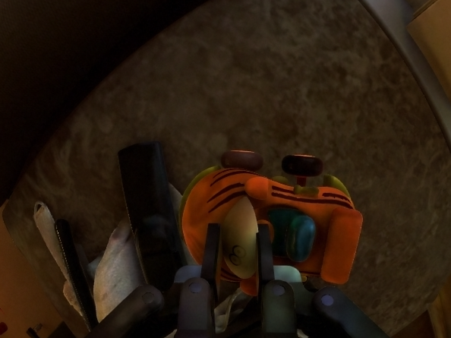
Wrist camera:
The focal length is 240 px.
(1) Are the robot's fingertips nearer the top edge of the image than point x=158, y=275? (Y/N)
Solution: Y
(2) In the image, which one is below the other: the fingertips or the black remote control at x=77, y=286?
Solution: the black remote control at x=77, y=286
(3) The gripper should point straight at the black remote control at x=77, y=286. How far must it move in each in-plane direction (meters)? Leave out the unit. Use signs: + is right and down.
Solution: -0.204, +0.140
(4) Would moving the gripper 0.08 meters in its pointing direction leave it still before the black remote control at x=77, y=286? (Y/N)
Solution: N
